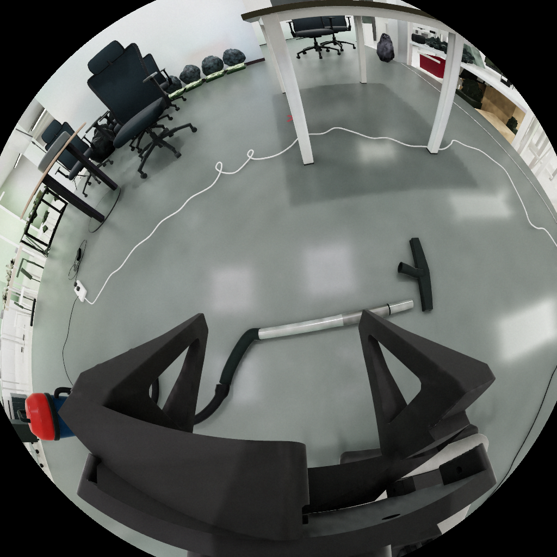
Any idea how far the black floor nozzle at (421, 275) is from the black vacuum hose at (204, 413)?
Just about 0.900 metres.

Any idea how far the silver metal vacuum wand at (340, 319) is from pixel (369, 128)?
Just about 1.123 metres.

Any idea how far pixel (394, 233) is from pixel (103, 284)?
Just about 1.720 metres.

